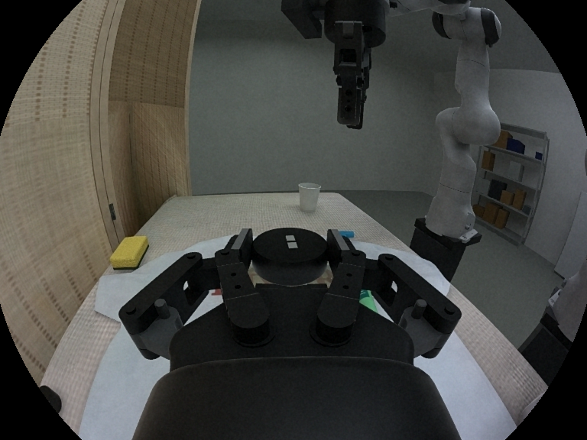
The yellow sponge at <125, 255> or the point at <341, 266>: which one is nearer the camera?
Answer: point at <341, 266>
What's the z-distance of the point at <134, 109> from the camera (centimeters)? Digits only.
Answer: 43.6
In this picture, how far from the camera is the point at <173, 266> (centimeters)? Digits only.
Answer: 9.2
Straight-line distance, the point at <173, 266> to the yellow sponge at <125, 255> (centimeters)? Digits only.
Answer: 36.7
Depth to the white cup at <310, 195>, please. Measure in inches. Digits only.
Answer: 25.2
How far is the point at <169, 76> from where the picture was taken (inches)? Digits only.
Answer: 22.1
